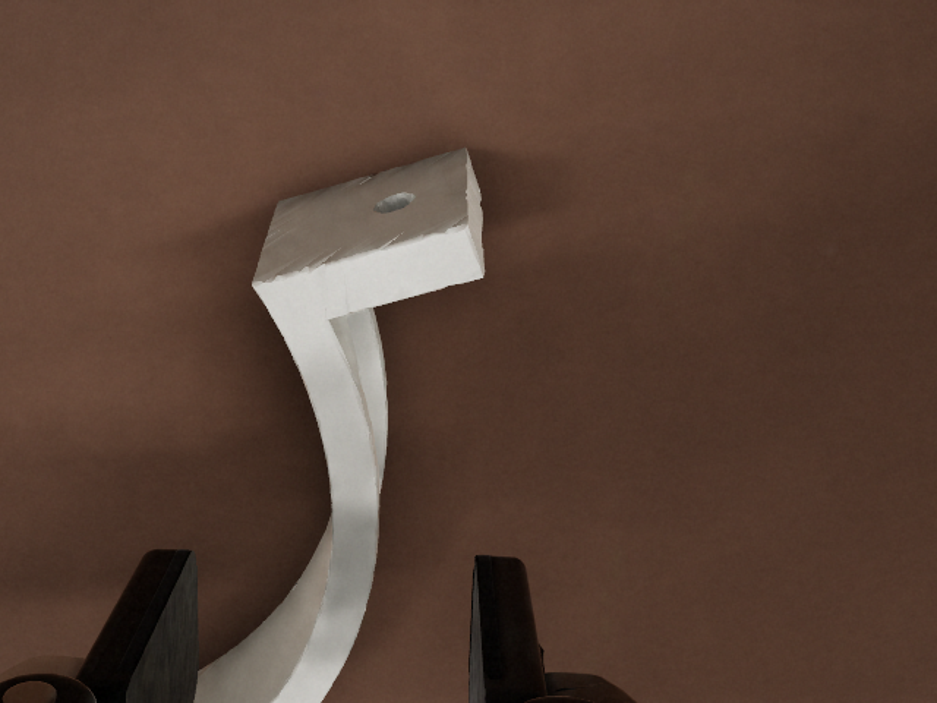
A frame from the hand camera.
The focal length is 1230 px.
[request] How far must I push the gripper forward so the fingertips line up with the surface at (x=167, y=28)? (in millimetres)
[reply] 18 millimetres
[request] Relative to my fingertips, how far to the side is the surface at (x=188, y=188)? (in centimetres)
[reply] 2.2 centimetres to the left
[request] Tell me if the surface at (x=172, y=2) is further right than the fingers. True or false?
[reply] false
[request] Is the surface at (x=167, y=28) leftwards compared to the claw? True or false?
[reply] true
